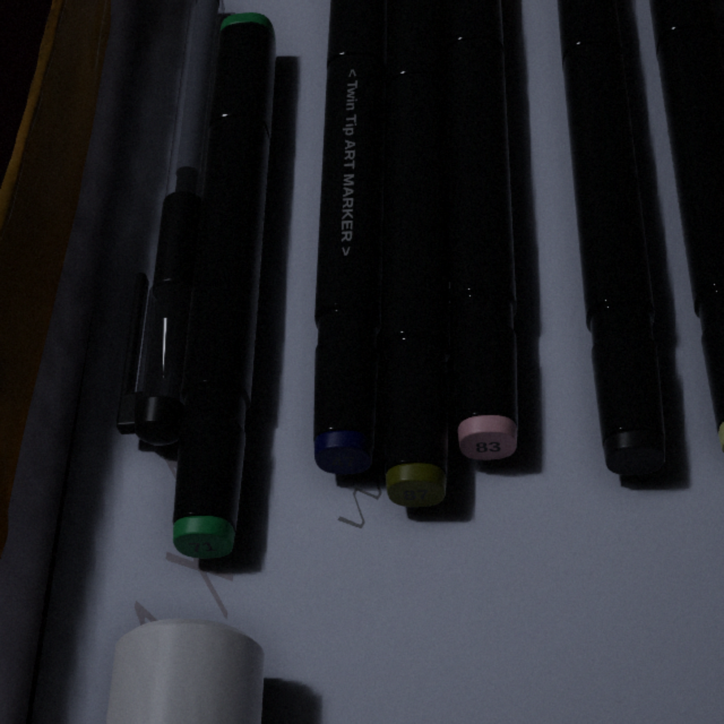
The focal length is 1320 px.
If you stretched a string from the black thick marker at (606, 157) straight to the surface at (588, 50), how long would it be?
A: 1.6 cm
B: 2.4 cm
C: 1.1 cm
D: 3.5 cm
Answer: D
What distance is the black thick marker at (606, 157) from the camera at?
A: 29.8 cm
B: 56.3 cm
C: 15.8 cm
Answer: A
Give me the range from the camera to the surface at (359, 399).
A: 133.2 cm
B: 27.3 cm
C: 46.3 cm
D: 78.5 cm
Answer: B
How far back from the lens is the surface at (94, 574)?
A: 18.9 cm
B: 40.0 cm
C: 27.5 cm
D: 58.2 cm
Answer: C
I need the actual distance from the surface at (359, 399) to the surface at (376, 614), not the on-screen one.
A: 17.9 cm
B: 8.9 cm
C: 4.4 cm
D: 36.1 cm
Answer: C
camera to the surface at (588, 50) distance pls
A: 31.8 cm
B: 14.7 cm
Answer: A
